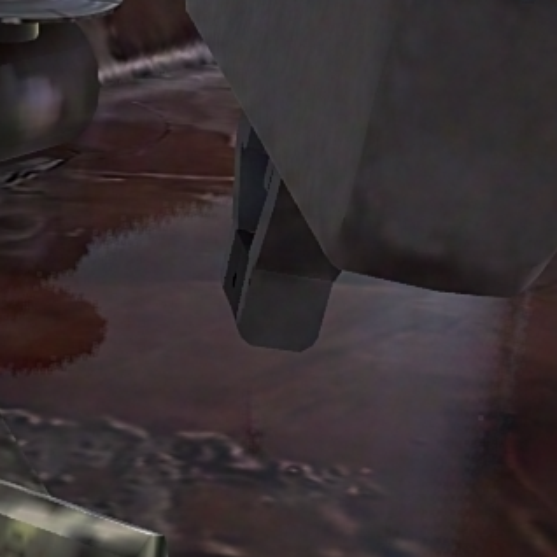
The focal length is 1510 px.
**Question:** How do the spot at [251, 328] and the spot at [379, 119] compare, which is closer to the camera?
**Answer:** spot at [379, 119]

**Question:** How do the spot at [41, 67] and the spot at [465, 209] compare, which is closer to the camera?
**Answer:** spot at [465, 209]

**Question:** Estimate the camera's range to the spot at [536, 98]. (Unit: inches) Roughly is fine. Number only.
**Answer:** 9

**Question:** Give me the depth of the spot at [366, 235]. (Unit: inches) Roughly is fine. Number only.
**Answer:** 9

